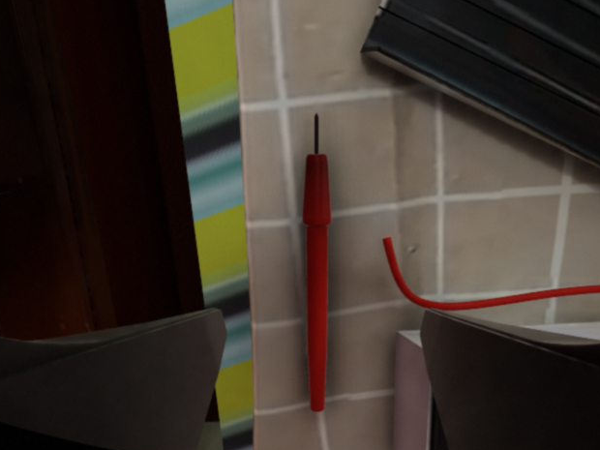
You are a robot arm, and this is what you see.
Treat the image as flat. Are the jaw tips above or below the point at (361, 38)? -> The jaw tips appear below the point at (361, 38) in the image.
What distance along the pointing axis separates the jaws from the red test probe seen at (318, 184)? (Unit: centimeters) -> Still 3.8 centimeters.
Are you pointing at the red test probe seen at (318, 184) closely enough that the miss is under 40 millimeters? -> Yep.
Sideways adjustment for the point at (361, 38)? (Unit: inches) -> Close to 0.5 inches to the right.
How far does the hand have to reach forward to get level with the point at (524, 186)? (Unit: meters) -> 0.048 meters in the pointing direction.
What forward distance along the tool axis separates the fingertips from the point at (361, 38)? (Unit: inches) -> Approximately 2.6 inches.
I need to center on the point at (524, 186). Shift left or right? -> Should be right.
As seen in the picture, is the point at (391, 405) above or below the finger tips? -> In the picture, the point at (391, 405) is below the finger tips.
